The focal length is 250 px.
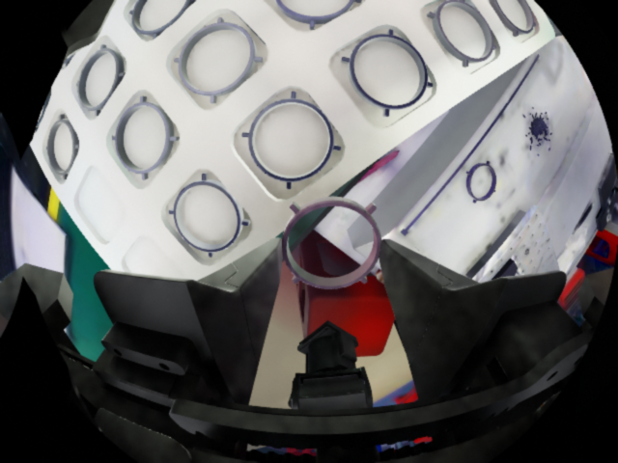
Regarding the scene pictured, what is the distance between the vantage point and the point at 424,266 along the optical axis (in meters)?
0.076

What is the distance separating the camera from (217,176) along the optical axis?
5.18 inches

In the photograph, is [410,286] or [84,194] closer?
[410,286]

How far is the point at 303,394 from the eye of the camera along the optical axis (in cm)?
20.7

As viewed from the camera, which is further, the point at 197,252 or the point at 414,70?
the point at 197,252

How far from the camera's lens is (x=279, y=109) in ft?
0.406

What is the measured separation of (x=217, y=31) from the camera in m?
0.103

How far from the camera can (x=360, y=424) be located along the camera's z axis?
0.088ft

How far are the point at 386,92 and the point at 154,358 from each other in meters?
0.153

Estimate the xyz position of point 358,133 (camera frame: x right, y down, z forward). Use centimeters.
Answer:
(2.7, -5.3, 12.4)

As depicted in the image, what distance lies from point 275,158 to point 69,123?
17.0cm

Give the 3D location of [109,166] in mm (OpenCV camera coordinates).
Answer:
(-137, -45, 125)

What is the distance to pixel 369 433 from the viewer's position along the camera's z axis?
0.026 m

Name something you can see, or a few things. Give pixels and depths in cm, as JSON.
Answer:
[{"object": "flat white board", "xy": [44, 250], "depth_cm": 27.1}]

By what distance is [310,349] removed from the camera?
0.303 meters

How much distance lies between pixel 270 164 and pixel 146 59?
0.358 ft

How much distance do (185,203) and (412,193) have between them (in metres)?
0.247

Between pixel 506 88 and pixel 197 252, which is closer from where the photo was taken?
pixel 197 252
